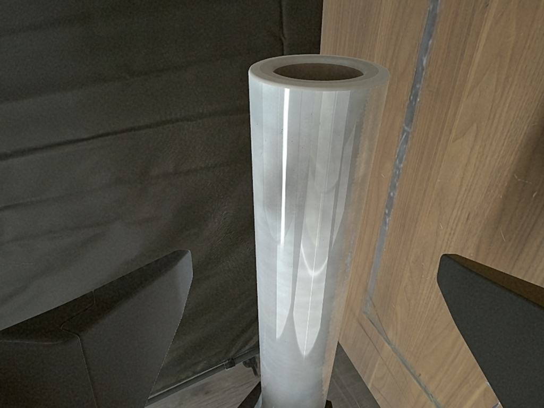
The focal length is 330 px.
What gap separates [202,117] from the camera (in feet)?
2.056

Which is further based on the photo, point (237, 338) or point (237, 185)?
point (237, 338)

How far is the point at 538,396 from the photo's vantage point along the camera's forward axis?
0.068 metres

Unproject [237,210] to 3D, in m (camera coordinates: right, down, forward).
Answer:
(-0.081, 0.016, 0.775)

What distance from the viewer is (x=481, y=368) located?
3.33 inches

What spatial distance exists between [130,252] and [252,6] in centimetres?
54.5

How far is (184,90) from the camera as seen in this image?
1.926 ft

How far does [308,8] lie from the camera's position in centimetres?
60.9

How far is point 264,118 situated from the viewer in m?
0.098

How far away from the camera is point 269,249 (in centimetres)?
12.7

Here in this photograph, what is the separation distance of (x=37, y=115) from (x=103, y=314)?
609mm

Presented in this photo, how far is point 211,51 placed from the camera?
576mm

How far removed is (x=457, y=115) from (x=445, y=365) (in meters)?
0.396

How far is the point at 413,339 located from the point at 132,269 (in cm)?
59.6

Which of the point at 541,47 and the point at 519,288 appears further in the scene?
the point at 541,47

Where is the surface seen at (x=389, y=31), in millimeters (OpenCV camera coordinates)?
(170, -249, 472)

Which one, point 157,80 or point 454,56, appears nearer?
point 454,56
